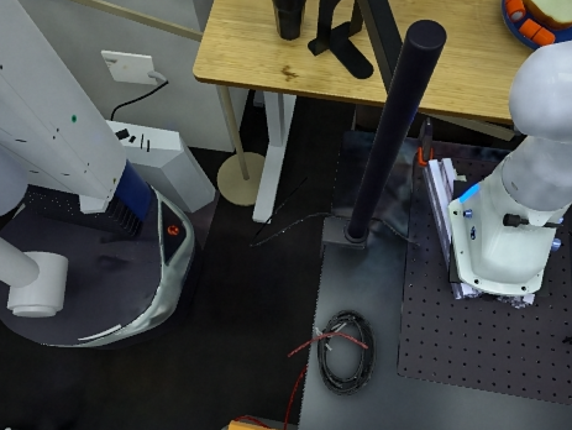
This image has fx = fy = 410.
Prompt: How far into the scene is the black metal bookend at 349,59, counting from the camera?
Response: about 34.3 in

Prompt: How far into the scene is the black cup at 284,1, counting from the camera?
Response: about 31.4 in

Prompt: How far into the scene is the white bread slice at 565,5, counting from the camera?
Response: about 34.6 in

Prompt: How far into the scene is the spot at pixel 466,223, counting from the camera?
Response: about 29.5 in

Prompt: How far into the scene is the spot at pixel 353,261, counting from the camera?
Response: about 31.7 in

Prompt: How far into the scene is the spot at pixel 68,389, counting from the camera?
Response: about 55.3 in

